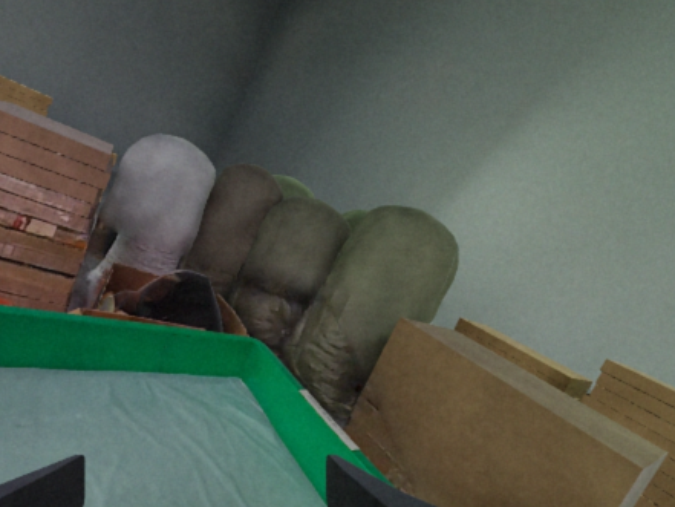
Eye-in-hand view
how far is pixel (325, 366) from pixel (268, 279) in real life
(Unit: feet)
Answer: 1.8 ft
Please tell me whether pixel (296, 216) or pixel (496, 506) is farther from the camera.
Answer: Pixel (296, 216)
How much distance separates the camera from pixel (140, 183), in feet?
Answer: 5.3 ft
Depth of pixel (101, 423) from the viewer, in feet?
Answer: 1.2 ft
So how far away from us is pixel (325, 366) in this picture, in feet?
Answer: 6.0 ft
Kindly provide the distance between pixel (296, 216) and pixel (496, 506). (Unit: feet)
Answer: 4.5 ft
I need to know: is pixel (268, 279) over 3 ft from the camera? Reply YES or NO.
Answer: YES
Distance of pixel (101, 423) relative to pixel (140, 183), in feet?
Answer: 5.1 ft
